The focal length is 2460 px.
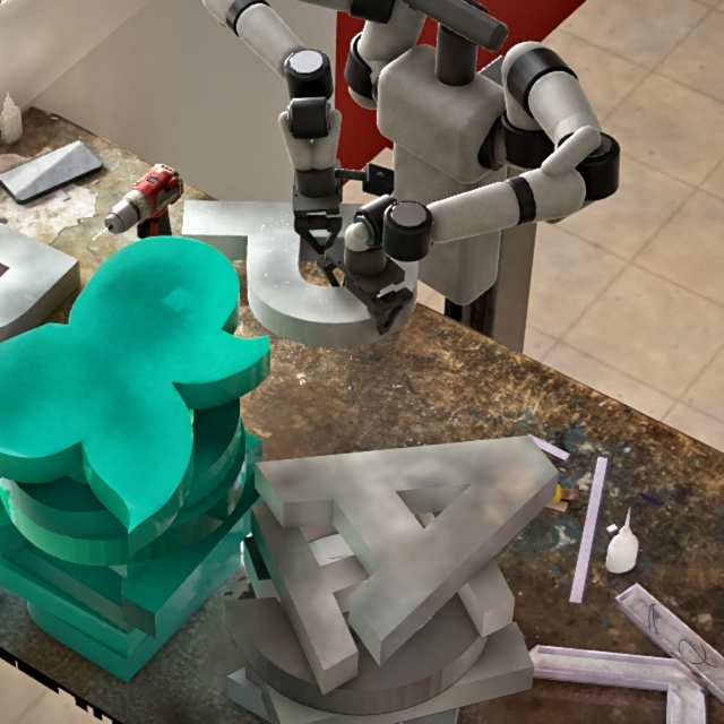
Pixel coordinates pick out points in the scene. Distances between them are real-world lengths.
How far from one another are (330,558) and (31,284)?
0.770 meters

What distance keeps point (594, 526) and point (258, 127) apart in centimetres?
163.4

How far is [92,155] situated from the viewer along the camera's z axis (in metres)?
4.039

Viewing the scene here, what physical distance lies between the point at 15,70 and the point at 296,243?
85.1cm

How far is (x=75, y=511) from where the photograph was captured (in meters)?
3.077

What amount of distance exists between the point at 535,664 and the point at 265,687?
42.1cm

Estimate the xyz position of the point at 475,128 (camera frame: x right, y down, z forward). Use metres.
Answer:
(0.165, -0.338, 3.565)

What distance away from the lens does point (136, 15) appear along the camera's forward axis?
14.181 feet

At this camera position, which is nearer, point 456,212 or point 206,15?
point 456,212

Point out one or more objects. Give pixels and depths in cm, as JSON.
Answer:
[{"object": "green lobed slab", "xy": [171, 294], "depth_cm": 327.9}, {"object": "silver metal letter", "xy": [479, 510], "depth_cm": 315.7}, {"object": "grey smartphone", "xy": [36, 173], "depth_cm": 400.5}, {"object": "red power drill", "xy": [165, 184], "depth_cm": 370.5}, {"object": "green letter", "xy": [131, 640], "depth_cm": 328.7}]

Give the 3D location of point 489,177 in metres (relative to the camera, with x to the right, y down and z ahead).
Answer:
(0.191, -0.277, 3.690)

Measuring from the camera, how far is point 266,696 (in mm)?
3160

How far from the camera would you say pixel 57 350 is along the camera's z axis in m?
3.202

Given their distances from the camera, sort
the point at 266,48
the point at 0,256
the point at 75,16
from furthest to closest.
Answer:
the point at 75,16 → the point at 0,256 → the point at 266,48

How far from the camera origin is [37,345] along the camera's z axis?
10.520ft

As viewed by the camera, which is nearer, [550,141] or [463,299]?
[550,141]

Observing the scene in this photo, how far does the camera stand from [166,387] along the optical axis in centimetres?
316.3

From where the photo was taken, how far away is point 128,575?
3.193 metres
